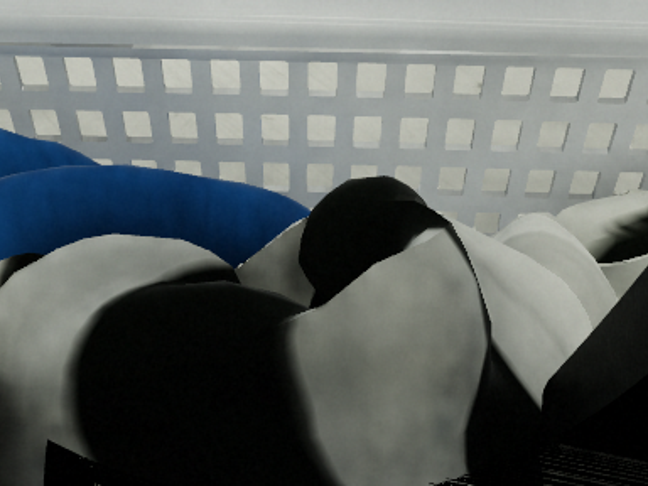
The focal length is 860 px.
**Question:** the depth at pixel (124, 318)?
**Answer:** 9.2 cm

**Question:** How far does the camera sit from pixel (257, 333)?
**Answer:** 9.0 cm

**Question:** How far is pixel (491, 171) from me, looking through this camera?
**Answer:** 28.9 cm

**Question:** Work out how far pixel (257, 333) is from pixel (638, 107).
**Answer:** 13.2 cm

